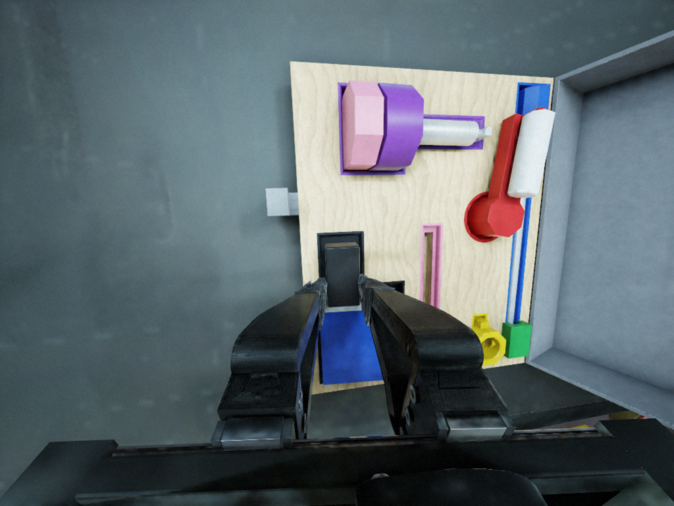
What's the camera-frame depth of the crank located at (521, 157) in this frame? The photo places the crank located at (521, 157) at a depth of 5.5 inches.
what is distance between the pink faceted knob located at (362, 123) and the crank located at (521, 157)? Measured point to point, the pink faceted knob located at (362, 123) and the crank located at (521, 157) are 3.9 inches apart.
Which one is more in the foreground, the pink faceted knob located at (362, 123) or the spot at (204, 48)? When the pink faceted knob located at (362, 123) and the spot at (204, 48) are compared by distance to the camera, the closer is the pink faceted knob located at (362, 123).
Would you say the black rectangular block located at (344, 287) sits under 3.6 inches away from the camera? no
